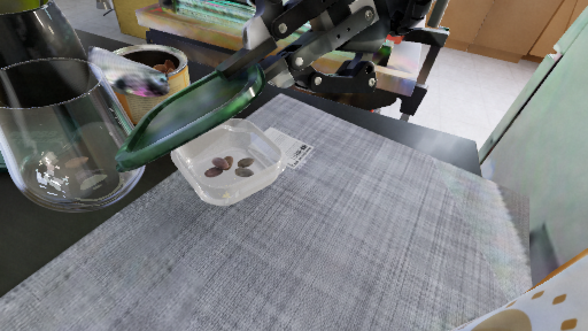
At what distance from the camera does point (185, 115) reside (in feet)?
0.539

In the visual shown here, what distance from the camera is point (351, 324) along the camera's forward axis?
0.673ft

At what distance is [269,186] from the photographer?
0.952 feet

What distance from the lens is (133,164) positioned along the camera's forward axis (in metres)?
0.148

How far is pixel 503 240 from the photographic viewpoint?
273 mm

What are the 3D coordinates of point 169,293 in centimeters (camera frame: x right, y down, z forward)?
(-8.8, 9.0, 20.7)

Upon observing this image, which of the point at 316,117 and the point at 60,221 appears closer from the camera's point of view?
the point at 60,221

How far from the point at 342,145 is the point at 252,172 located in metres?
0.121

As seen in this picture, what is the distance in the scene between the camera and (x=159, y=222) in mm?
248

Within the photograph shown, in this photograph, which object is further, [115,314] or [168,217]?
[168,217]

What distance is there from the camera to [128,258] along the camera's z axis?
22.2 centimetres

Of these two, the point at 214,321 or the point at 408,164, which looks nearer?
the point at 214,321

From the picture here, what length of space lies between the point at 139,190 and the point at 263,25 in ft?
0.624

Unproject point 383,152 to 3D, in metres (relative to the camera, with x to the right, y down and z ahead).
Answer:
(0.106, -0.016, 0.349)

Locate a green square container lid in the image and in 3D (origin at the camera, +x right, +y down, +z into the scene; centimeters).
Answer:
(134,153), at (-8.0, -0.6, 14.8)

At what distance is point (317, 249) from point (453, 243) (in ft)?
0.412

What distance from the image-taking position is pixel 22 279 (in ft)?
0.670

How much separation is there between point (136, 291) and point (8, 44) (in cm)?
25.7
